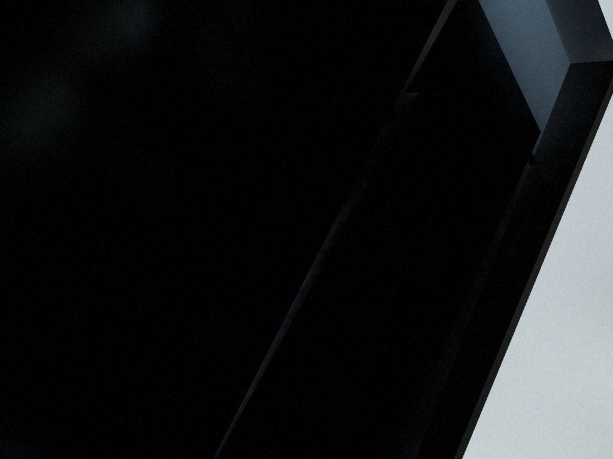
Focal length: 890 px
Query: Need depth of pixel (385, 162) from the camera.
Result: 2.77 m.
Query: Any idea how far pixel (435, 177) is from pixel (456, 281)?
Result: 0.40 m.
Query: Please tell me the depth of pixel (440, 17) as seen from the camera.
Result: 3.09 m.
